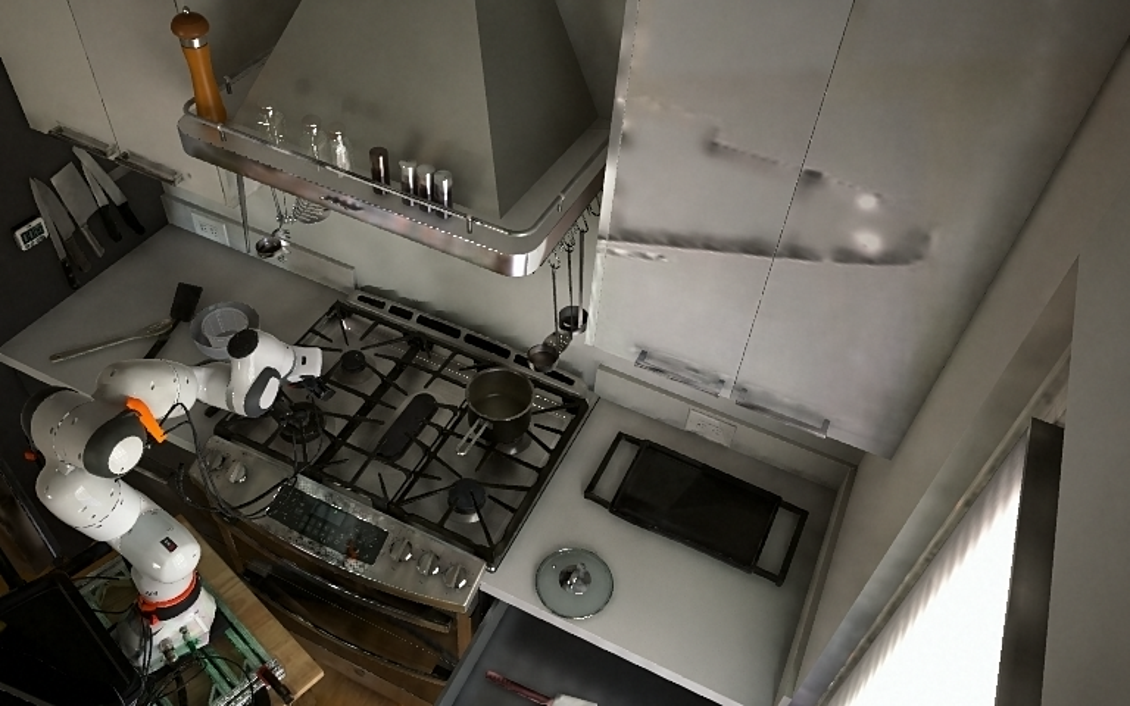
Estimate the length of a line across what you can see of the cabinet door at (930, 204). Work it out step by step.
Real span: about 31.6 cm
Edge pixels: (803, 163), (1019, 233)
Span in the image = sqrt((1019 - 803)^2 + (233 - 163)^2) = 227 px
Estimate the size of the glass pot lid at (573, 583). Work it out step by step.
Real span: about 17.3 cm
Edge pixels: (535, 583), (613, 583)
Span in the image = 613 - 535 = 78 px
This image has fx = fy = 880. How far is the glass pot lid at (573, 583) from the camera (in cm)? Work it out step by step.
Depth = focal length * real span / span in the image = 880 * 17.3 / 78 = 195.2 cm
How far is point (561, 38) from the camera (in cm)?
169.8
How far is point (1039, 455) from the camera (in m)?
0.94
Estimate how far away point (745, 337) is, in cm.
159.1
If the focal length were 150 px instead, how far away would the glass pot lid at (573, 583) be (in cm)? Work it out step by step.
Depth = focal length * real span / span in the image = 150 * 17.3 / 78 = 33.3 cm
